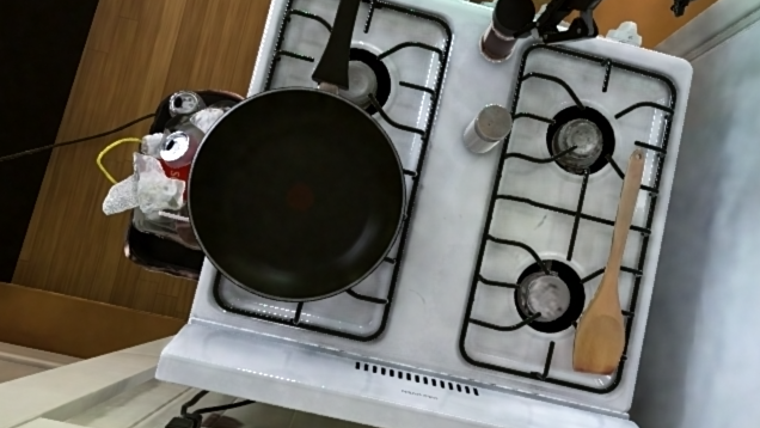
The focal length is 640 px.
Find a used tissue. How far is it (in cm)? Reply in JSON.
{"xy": [135, 190], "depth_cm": 102.8}
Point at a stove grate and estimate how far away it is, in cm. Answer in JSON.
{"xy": [373, 2], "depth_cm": 85.4}
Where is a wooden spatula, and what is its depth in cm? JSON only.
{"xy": [595, 326], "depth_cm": 84.1}
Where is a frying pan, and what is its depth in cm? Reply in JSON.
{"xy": [288, 227], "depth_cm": 81.4}
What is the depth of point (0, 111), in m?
1.712
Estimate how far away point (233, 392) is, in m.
0.721
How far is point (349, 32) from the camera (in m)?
0.775
